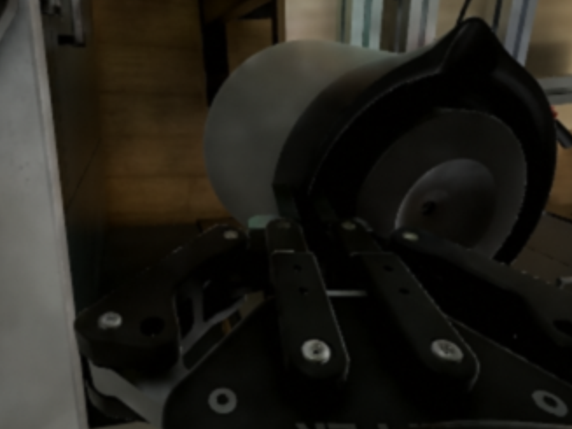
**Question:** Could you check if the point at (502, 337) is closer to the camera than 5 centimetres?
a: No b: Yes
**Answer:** a

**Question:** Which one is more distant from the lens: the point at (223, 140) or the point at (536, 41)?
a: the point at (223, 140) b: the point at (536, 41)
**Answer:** b

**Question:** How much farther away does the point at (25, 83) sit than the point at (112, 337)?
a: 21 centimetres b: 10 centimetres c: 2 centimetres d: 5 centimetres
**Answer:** a

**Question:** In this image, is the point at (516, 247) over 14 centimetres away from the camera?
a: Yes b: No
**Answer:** a

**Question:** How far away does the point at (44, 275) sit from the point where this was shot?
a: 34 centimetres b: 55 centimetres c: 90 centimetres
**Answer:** a

